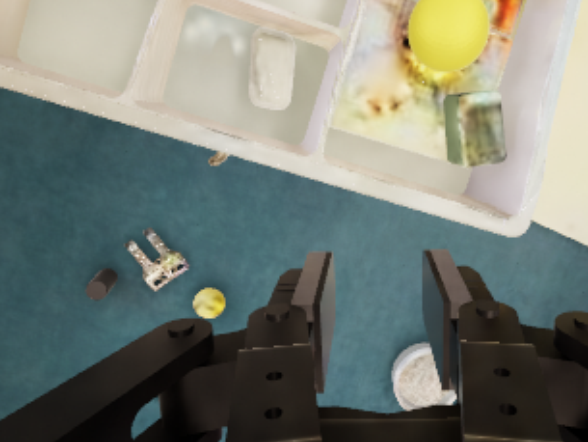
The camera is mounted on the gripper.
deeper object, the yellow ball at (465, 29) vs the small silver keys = the small silver keys
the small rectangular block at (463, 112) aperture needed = 2.3 cm
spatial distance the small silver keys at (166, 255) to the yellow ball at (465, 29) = 31.1 cm
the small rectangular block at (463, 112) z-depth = 21.6 cm
